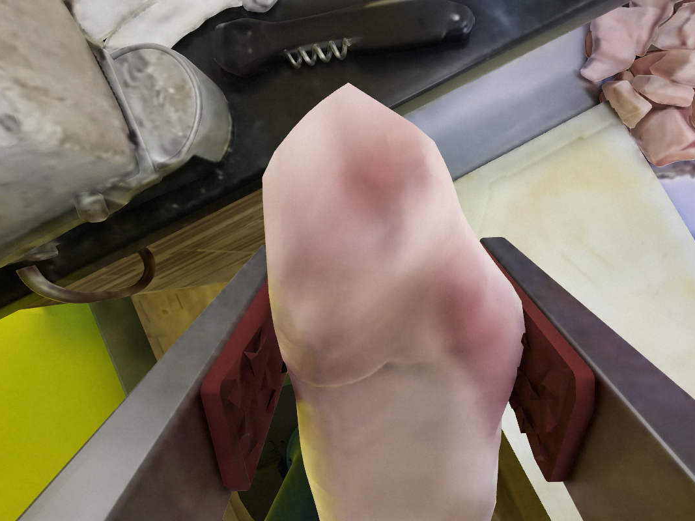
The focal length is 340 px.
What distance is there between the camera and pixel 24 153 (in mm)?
122

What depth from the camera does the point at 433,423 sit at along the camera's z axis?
48mm

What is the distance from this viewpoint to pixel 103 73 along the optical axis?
0.17 meters

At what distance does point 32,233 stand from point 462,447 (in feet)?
0.70

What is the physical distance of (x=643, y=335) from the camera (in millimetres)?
321

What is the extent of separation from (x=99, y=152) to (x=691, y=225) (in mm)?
489

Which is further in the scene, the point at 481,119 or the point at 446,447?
the point at 481,119

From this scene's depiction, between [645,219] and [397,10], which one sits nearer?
[397,10]

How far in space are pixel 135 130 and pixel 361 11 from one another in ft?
0.40

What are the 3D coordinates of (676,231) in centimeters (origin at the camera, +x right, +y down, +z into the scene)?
(33.2, -2.9, 31.5)

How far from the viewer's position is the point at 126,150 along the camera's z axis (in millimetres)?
160

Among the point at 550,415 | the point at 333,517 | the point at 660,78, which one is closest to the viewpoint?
the point at 550,415

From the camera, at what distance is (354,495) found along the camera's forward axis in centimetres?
5.4

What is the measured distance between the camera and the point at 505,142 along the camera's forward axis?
0.35 metres

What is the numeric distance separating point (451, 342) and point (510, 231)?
345 mm

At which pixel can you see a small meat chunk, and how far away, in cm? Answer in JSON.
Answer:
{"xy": [685, 70], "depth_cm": 27.5}

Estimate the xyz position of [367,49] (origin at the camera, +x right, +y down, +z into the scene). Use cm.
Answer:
(1.1, -10.6, 17.0)

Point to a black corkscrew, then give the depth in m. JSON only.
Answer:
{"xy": [400, 27], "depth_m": 0.164}

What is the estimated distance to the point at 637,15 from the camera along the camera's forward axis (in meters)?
0.31
